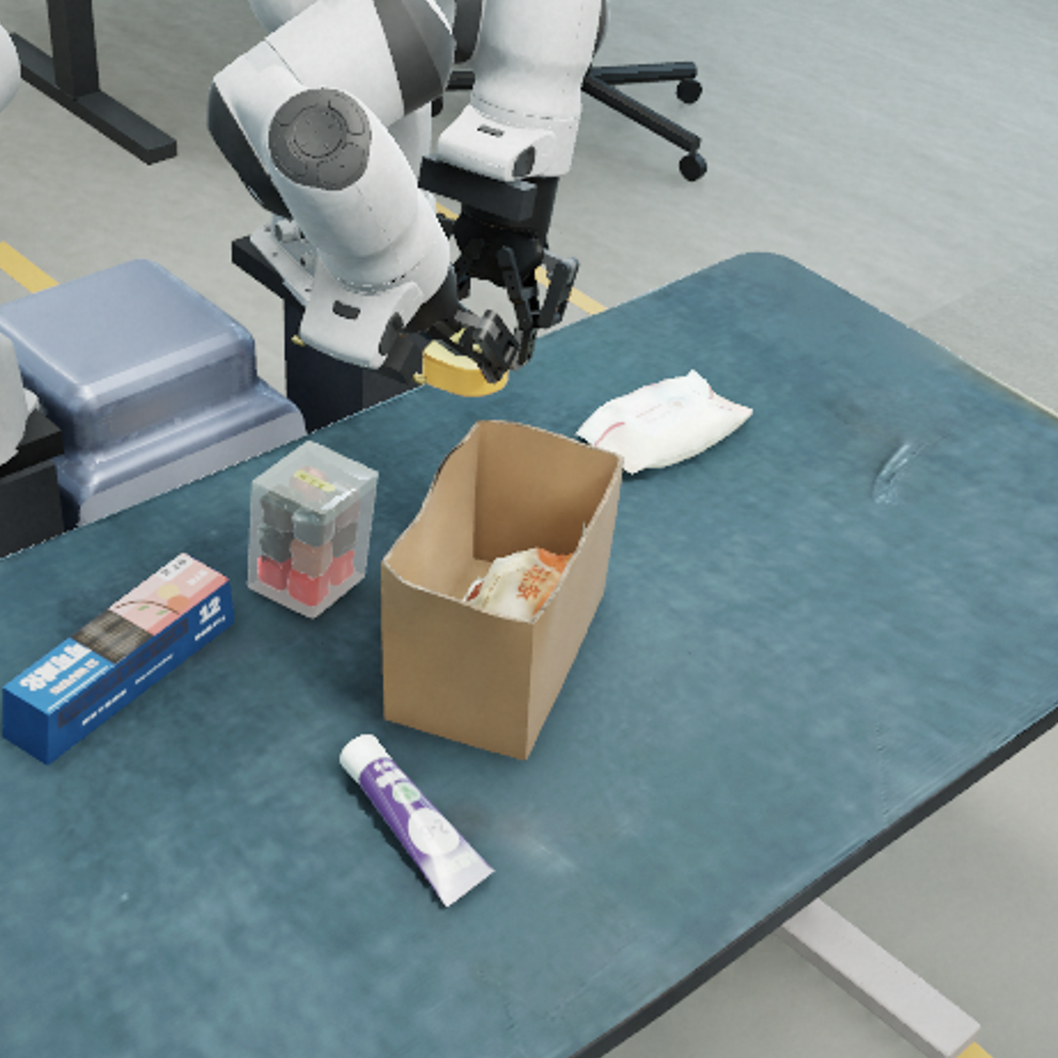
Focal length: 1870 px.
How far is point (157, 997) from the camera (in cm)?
131.0
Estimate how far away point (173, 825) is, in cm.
143.1
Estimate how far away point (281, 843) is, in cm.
142.9
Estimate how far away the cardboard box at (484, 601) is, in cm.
163.8
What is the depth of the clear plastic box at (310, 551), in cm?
160.3
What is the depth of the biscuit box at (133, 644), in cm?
154.7
